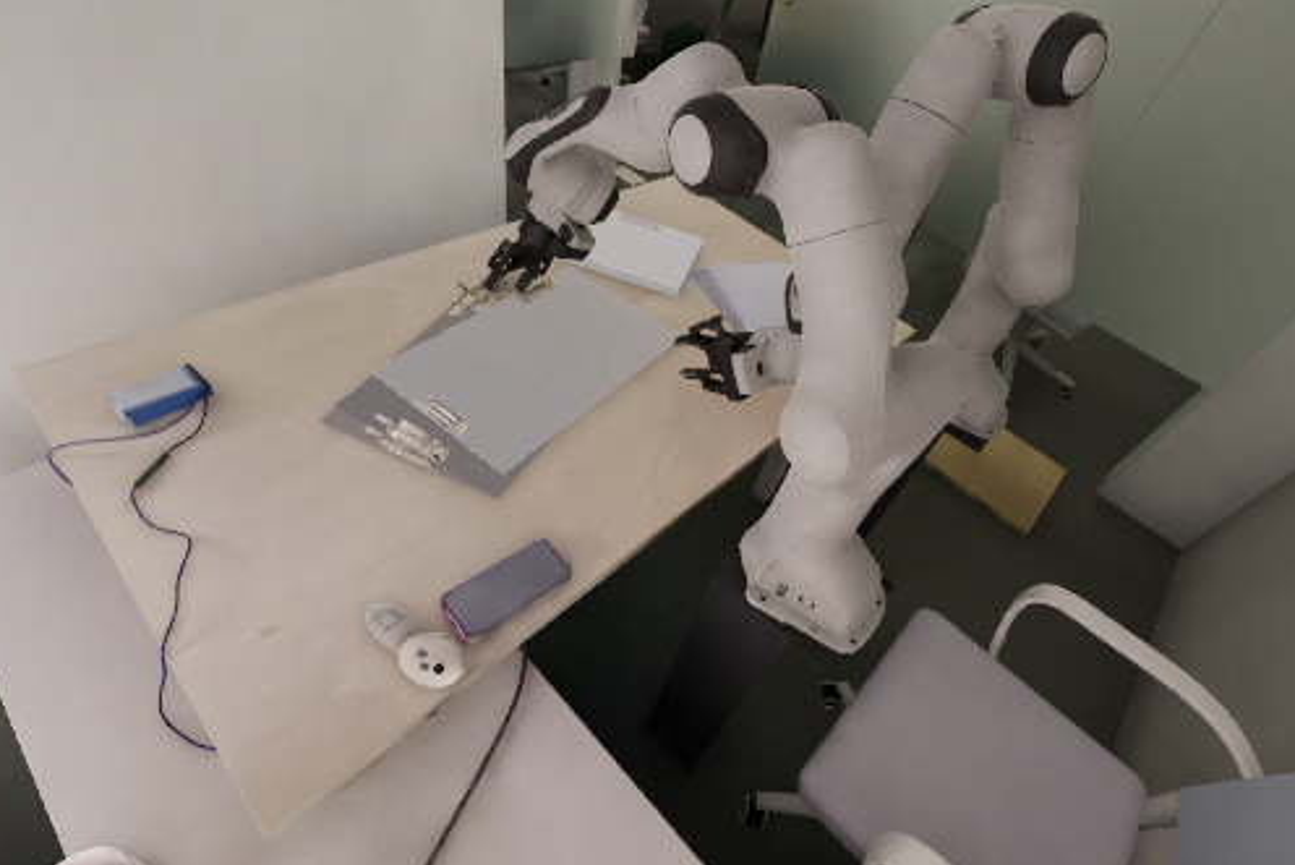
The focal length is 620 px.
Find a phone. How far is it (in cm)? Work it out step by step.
Position in the image: (473, 607)
Endpoints: (451, 623), (558, 555)
Size in the image = √((558 − 451)² + (623 − 555)²) = 127 px
True size ≈ 15.9 cm
Depth = focal length × true size / size in the image = 620 × 15.9 / 127 = 77.6 cm
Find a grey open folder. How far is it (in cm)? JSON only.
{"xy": [385, 403], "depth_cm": 100.3}
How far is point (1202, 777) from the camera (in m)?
1.259
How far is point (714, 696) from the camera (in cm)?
114.3
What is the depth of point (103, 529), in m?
0.788
